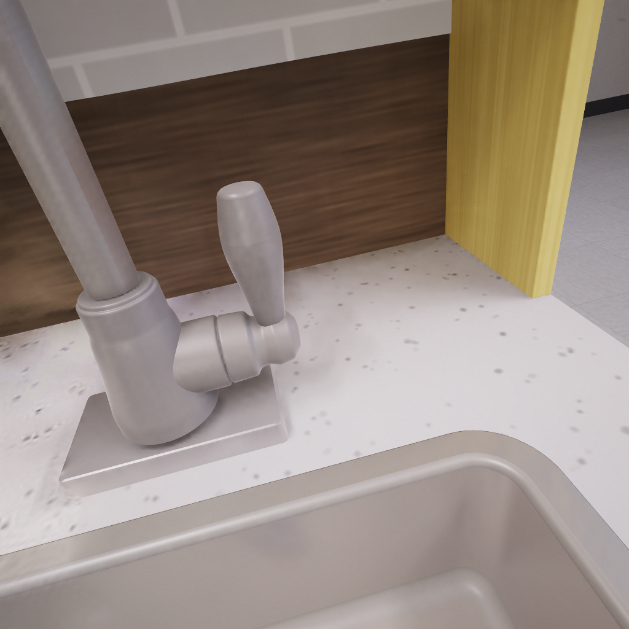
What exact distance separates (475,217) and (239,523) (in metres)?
0.228

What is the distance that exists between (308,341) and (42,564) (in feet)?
0.477

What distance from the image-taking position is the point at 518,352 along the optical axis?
20.1 cm

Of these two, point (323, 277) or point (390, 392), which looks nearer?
point (390, 392)

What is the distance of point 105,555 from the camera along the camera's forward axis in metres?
0.144

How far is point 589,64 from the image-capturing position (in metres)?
0.175

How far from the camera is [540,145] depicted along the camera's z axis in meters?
0.200

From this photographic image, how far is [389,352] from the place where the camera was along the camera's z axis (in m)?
0.215

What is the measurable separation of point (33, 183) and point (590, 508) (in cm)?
19.8

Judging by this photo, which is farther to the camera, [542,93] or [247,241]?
[542,93]

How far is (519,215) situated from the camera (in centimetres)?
22.8

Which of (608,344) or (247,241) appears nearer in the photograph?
(247,241)

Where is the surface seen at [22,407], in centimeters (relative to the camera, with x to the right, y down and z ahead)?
(-15.5, 5.0, 22.3)

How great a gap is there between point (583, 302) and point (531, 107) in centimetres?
122.1

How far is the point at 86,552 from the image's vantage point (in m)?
0.146

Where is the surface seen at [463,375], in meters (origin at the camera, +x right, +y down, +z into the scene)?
(0.069, 0.028, 0.194)

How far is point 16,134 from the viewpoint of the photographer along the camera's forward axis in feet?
0.377
